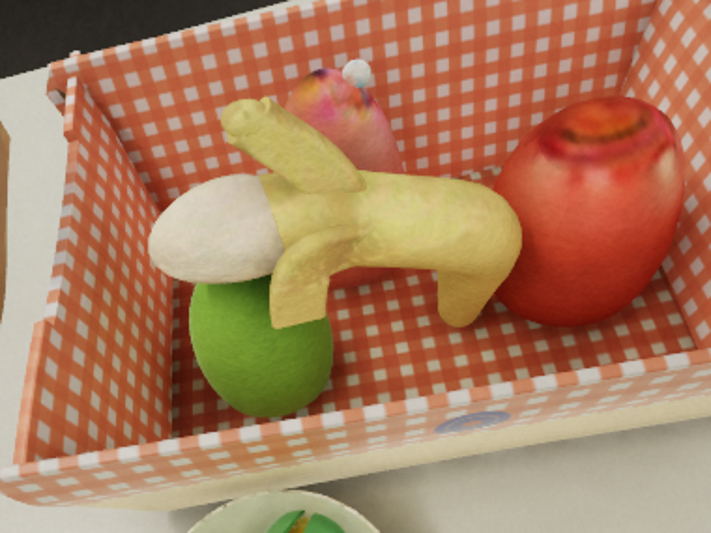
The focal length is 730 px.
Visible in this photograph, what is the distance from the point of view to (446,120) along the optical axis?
333 mm

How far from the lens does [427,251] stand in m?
0.221

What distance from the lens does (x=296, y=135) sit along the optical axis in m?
0.196

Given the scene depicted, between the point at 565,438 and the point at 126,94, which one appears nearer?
the point at 565,438

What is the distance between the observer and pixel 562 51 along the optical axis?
1.052ft

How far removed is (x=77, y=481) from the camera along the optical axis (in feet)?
0.621

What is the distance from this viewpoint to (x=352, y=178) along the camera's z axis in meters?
0.210

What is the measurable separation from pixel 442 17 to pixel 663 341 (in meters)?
0.154

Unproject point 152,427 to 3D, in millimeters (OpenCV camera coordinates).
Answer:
(-77, 61, 269)

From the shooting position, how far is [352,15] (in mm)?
293

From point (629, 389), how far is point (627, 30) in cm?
18.4

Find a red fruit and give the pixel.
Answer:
(565,273)

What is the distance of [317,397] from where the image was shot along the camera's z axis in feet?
0.953

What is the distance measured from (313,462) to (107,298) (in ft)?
0.315

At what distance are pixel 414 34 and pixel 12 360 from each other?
0.749ft

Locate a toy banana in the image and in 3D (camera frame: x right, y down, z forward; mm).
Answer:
(429,223), at (21, -12, 218)

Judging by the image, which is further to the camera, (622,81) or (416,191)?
(622,81)

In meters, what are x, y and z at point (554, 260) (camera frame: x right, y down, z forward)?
(0.068, -0.002, 0.260)

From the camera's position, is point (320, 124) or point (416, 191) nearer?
point (416, 191)
